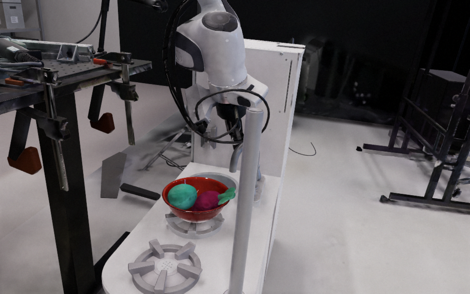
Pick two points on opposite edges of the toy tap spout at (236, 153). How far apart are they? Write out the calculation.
True size ≈ 7.6 cm
Edges: (231, 172), (239, 144)
Apparent size = √((239 − 231)² + (172 − 144)²) = 29 px
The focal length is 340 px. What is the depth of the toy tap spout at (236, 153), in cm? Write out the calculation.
Distance from the camera = focal length × true size ÷ apparent size = 340 × 7.6 ÷ 29 = 89.1 cm
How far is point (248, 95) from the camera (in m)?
0.709
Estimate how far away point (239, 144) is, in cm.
86.3
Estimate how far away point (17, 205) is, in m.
1.538
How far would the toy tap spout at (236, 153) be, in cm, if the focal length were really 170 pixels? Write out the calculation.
Distance from the camera = focal length × true size ÷ apparent size = 170 × 7.6 ÷ 29 = 44.6 cm
